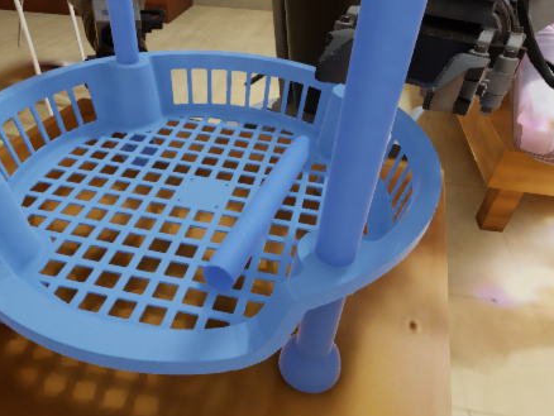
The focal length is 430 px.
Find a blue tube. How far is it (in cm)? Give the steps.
Location: (373, 71)
Edge pixels: (345, 85), (399, 100)
Size in pixels = sqrt((399 - 345)^2 + (100 - 85)^2) = 56 px
Physical size ≈ 2.1 cm
Distance = focal length * physical size / size in pixels = 430 * 2.1 / 56 = 16.1 cm
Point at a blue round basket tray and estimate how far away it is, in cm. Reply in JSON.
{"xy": [0, 237], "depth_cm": 25.4}
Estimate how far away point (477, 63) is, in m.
0.18
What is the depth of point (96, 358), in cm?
21.3
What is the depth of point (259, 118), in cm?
45.4
